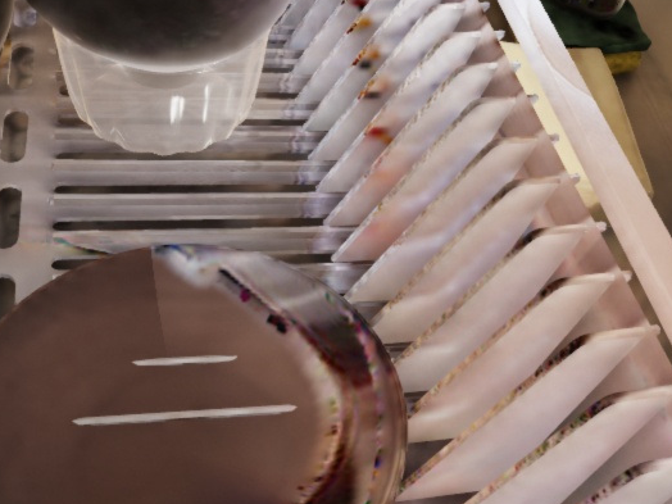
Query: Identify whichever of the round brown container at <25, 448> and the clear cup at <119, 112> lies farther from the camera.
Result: That would be the clear cup.
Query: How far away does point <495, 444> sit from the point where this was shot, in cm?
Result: Depth: 25.9 centimeters.
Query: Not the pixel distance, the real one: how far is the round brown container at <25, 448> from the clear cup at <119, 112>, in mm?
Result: The distance is about 123 millimeters.
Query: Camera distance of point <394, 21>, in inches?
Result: 13.5 inches from the camera.
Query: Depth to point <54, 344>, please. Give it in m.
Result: Its depth is about 0.284 meters.
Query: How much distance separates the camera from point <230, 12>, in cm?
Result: Approximately 28.9 centimeters.
